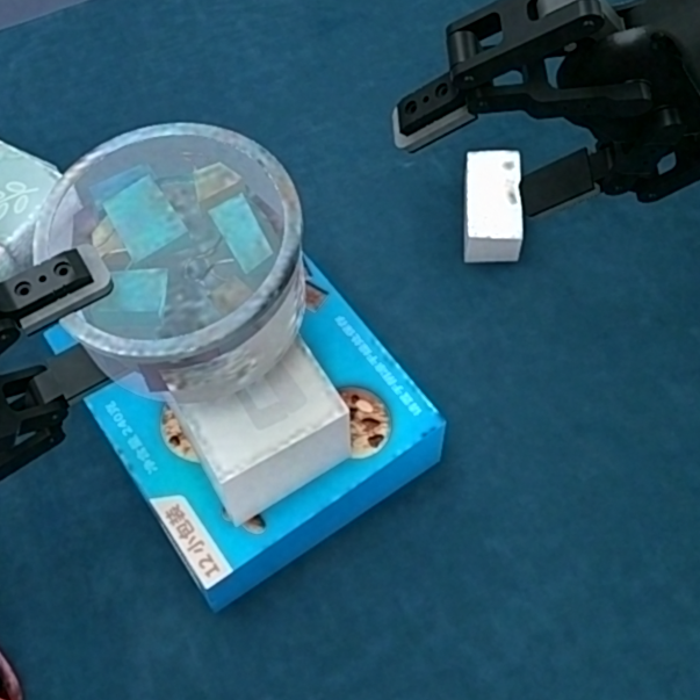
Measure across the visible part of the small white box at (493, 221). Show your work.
Actual size ≈ 6.4 cm
Opposite edges: (493, 151), (493, 260)
Size in the image = 260 - 151 = 109 px
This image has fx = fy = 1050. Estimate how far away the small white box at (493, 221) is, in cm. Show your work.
Depth = focal length · actual size / size in the image = 1050 · 6.4 / 109 = 61.7 cm
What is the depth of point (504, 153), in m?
0.608
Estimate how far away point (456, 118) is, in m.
0.423
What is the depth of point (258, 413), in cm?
45.6
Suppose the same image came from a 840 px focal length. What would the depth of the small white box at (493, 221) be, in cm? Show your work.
Depth = focal length · actual size / size in the image = 840 · 6.4 / 109 = 49.3 cm
